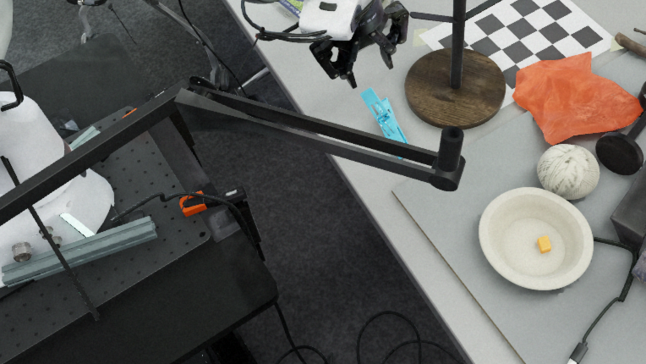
Judging by the image, how wide do you think the cream bowl at (505,239) is? (Unit: cm) Tell me briefly. I'd say 15.8 centimeters.
